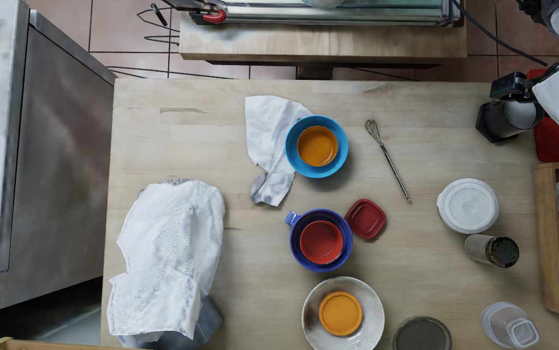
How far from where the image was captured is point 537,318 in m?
0.724

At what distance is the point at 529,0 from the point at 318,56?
39.7cm

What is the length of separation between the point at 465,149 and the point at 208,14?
1.881 feet

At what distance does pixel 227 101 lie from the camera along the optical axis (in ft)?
2.546

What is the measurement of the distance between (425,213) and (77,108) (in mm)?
892

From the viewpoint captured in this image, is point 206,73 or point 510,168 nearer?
point 510,168

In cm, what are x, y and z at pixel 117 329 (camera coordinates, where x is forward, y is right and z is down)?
(57.1, -23.5, 22.4)

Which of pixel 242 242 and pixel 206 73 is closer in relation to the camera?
pixel 242 242

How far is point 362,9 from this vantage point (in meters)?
0.792

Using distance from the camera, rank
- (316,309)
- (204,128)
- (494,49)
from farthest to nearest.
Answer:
1. (494,49)
2. (204,128)
3. (316,309)

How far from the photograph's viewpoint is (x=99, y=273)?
1.175 m

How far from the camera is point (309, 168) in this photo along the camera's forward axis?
753mm

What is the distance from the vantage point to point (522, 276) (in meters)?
0.732

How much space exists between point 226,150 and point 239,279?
9.68 inches

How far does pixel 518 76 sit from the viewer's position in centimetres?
58.3

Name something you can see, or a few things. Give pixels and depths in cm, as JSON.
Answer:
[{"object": "white lidded container", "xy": [468, 206], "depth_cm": 66.9}, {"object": "clear plastic containers", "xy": [523, 334], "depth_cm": 64.5}, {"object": "black holder", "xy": [500, 126], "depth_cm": 70.1}, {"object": "orange bowl", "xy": [323, 142], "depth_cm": 75.7}, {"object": "jar", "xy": [475, 249], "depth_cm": 68.4}, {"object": "small metal whisk", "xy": [390, 160], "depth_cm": 75.1}]

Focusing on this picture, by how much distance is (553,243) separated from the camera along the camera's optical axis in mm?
694

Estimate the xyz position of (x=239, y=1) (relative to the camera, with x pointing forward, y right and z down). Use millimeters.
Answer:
(799, -80, -351)
